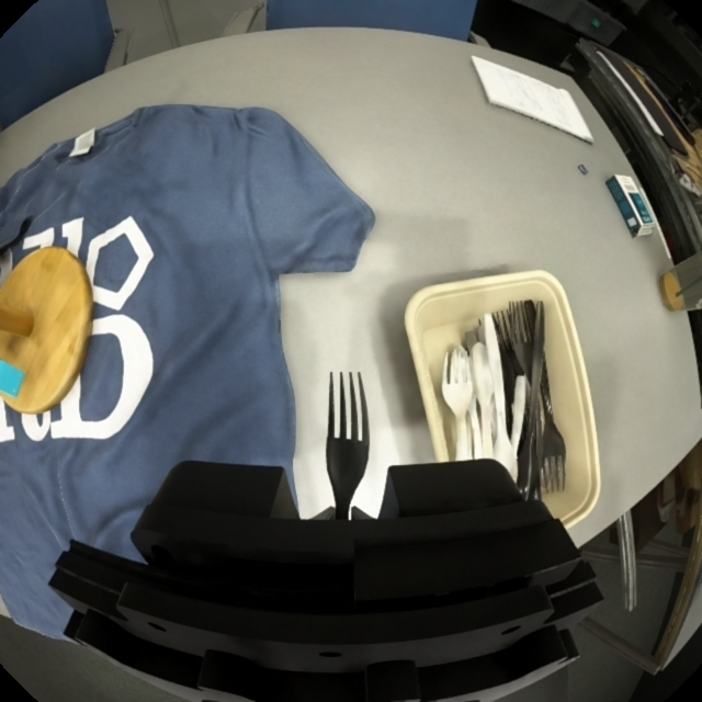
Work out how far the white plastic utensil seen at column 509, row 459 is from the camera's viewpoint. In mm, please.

around 225 millimetres

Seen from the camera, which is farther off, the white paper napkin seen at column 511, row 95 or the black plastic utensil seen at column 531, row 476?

the white paper napkin

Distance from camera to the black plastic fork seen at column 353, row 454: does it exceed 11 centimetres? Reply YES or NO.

YES

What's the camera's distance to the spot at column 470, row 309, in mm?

around 246 millimetres

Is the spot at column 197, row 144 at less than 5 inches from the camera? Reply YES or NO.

NO

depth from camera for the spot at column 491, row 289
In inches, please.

around 8.9 inches

